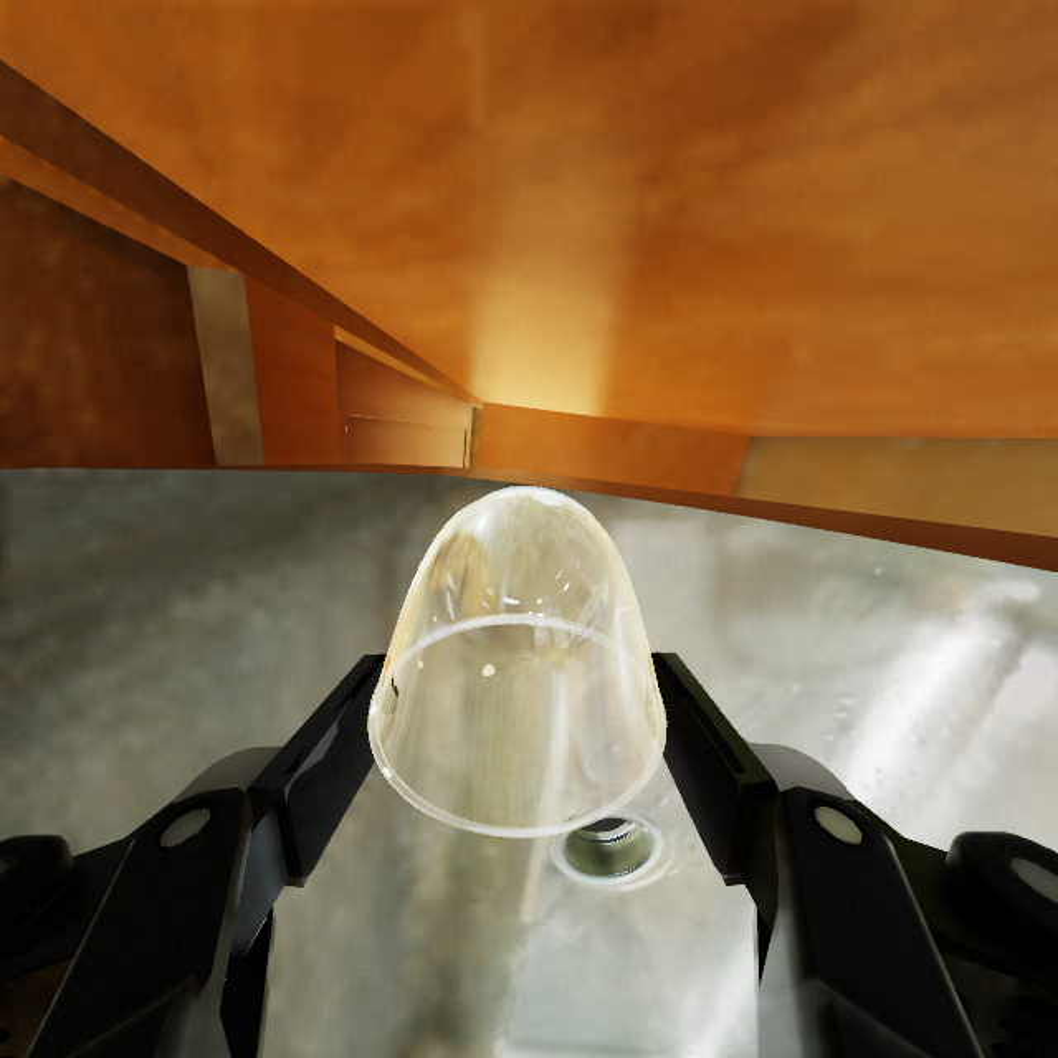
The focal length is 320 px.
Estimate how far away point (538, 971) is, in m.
0.352
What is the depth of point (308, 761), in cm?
5.5
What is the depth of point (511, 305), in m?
0.149
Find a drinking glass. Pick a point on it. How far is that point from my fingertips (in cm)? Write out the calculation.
Where the fingertips would meet: at (520, 672), depth ≈ 9.6 cm
Drinking glass: at (521, 673), depth ≈ 14.5 cm
Forward = object depth - fingertip depth = 14.5 - 9.6 = 4.9 cm
Right of the fingertips ≈ -0.1 cm
Down from the fingertips ≈ 2.4 cm
Total distance = √(forward² + right² + down²) = √(4.9² + (-0.1)² + 2.4²) = 5.5 cm
